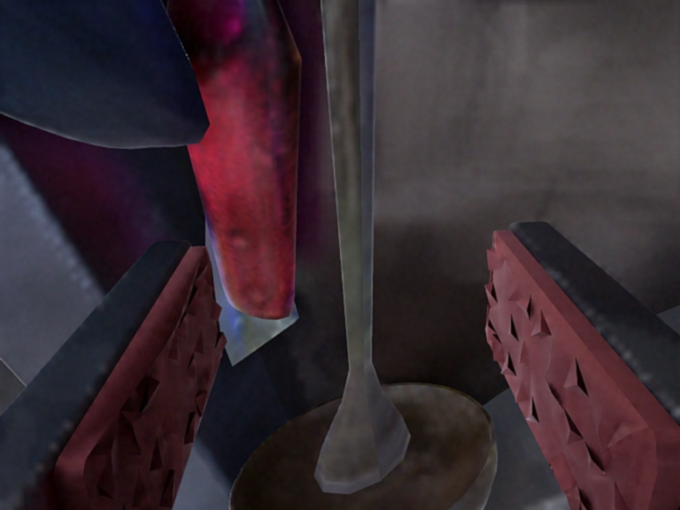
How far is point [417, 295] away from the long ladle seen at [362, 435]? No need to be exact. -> That's roughly 7 cm.
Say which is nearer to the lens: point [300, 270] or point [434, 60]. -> Point [434, 60], by the look of it.
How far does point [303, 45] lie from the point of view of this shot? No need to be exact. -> Approximately 15 cm.
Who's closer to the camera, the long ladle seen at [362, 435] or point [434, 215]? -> Should be the long ladle seen at [362, 435].
